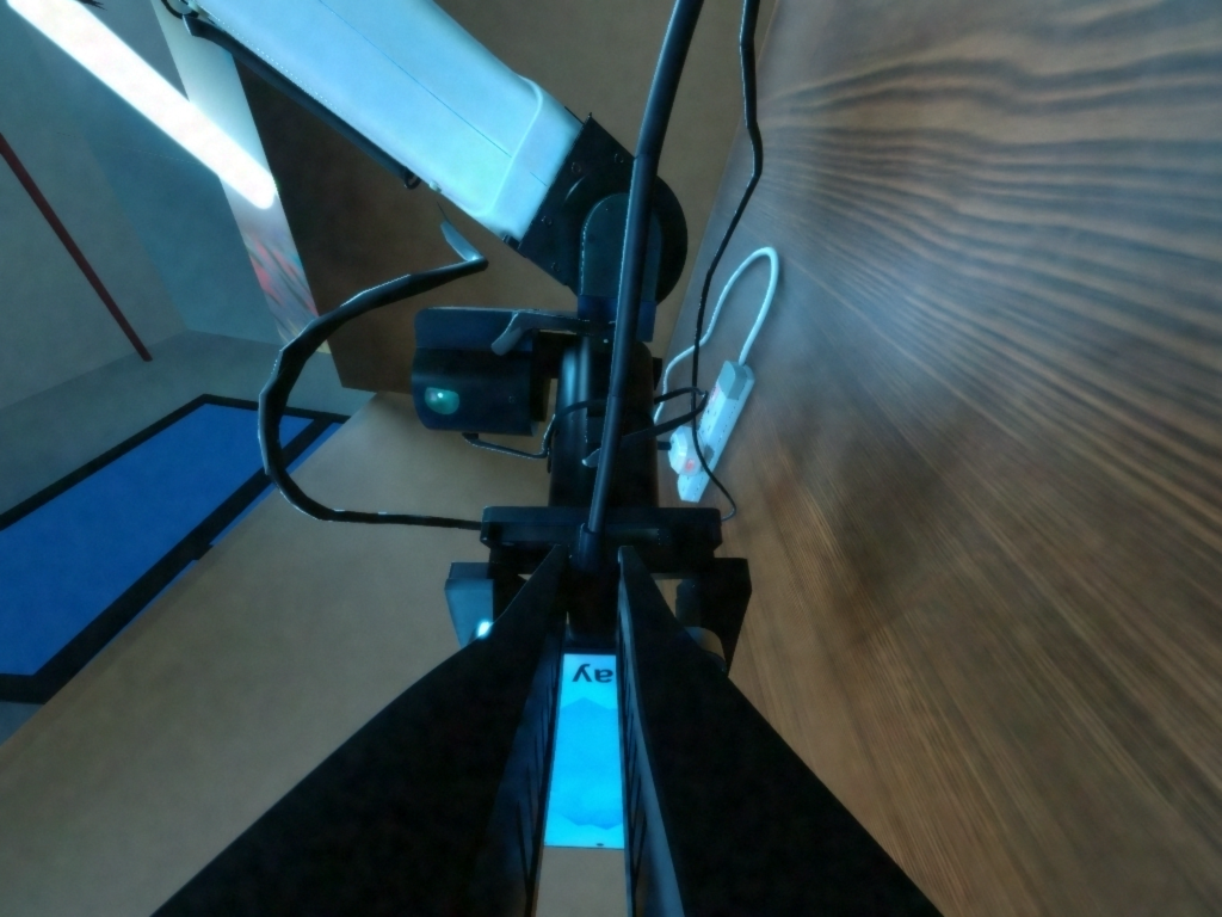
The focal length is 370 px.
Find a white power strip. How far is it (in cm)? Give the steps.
Position in the image: (729, 395)
Edges: (705, 447), (742, 365)
Apparent size = sqrt((742 - 705)^2 + (447 - 365)^2) = 90 px
Real size: about 11.0 cm
Depth = focal length * real size / apparent size = 370 * 11.0 / 90 = 45.2 cm
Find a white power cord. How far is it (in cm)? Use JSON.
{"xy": [723, 296], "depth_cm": 54.2}
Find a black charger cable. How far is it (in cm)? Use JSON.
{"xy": [639, 239], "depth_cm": 5.7}
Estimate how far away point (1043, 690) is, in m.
0.149
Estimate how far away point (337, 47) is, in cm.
13.6
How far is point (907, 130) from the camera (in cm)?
26.1
